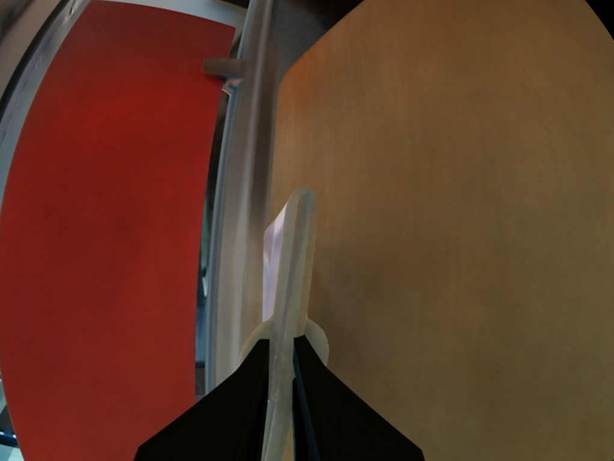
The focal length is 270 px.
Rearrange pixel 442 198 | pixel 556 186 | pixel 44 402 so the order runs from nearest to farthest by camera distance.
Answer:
pixel 556 186
pixel 442 198
pixel 44 402

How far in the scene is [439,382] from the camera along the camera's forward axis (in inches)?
5.37

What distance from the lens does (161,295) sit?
1.029 ft

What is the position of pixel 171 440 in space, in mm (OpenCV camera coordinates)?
(-25, 40, 36)

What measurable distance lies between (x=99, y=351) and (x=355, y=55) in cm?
46.4

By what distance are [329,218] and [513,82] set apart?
19.0cm

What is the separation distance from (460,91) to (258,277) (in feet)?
1.03

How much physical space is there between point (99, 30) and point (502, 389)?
0.64 meters

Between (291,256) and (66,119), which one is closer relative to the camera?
(291,256)

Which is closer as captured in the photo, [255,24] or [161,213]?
[161,213]

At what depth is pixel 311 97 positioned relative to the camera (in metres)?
0.31

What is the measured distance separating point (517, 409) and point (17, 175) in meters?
0.54

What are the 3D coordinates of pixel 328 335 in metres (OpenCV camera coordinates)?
(0.020, 0.093, 0.230)

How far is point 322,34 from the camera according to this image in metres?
0.51

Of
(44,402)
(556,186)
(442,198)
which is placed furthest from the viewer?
(44,402)

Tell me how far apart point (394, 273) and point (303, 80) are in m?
0.28

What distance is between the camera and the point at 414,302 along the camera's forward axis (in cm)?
16.6

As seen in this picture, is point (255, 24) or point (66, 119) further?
point (255, 24)

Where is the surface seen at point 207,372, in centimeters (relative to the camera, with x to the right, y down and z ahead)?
(-14.9, 21.7, 35.6)

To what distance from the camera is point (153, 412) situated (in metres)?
0.28

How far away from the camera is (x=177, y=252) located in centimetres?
33.3

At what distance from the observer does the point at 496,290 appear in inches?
4.78

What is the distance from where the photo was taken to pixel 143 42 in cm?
32.0
